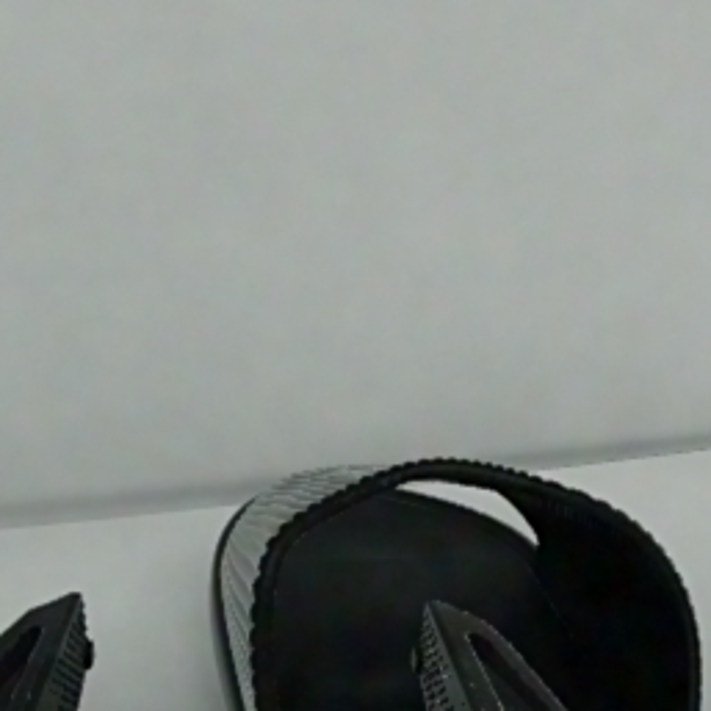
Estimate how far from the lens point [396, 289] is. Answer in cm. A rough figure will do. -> 30
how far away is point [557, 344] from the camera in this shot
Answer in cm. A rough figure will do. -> 33
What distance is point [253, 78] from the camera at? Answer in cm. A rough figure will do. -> 27
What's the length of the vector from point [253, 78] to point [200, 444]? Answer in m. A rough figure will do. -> 0.13
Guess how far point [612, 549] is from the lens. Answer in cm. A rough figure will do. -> 18
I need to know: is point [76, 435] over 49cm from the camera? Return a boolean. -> false
